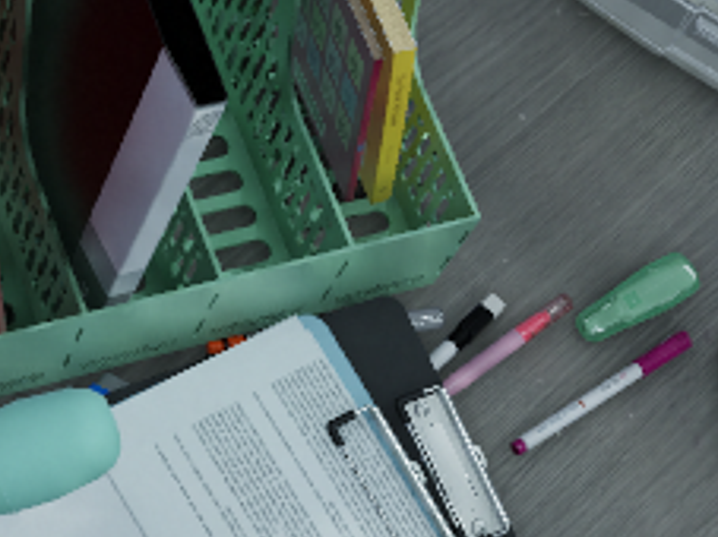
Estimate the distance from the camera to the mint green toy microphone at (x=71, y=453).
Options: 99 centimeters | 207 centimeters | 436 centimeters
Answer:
99 centimeters
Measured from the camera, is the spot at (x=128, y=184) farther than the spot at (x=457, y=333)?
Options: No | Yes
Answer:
No
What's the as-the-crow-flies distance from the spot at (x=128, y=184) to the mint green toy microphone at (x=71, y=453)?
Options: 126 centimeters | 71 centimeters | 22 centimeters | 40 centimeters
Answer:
22 centimeters
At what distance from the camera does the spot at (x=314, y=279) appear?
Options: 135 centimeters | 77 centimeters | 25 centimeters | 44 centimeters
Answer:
135 centimeters
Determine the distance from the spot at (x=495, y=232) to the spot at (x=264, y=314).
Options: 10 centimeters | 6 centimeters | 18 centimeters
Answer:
18 centimeters
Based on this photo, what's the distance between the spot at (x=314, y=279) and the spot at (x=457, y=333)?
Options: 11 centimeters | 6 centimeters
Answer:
11 centimeters
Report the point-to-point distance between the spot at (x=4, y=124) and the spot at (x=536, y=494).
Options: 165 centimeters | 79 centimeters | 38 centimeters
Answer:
38 centimeters
